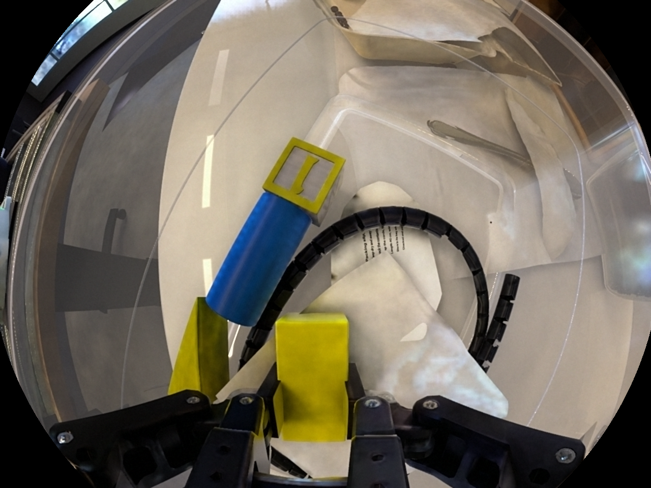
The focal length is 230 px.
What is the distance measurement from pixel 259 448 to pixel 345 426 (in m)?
0.044

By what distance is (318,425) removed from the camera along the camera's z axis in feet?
0.262

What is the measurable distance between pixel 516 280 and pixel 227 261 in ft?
0.512

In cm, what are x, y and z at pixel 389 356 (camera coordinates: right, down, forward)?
(3.6, 6.2, 11.5)

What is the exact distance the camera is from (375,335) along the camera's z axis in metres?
0.116

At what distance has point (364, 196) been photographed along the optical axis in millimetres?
129

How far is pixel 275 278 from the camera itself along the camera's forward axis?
10.3 cm

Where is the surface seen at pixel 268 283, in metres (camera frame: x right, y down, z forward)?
(-0.026, 0.018, 0.100)

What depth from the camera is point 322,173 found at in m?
0.102

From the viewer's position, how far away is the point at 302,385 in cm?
8.4

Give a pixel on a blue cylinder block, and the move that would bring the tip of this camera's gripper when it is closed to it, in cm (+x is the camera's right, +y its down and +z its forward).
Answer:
[252, 283], offset (-2.6, -5.3, -1.0)

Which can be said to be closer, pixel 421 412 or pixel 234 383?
pixel 421 412

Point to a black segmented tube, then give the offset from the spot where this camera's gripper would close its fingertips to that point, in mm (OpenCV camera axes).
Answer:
(323, 241), offset (4, -71, 10)

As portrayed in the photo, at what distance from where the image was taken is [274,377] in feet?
0.282

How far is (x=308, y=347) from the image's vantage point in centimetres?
8.7

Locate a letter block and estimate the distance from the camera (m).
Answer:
(294, 172), 0.102 m

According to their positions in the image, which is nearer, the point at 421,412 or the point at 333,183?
the point at 421,412

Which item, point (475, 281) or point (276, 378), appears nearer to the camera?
point (276, 378)

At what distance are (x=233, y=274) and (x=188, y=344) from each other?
0.045 m
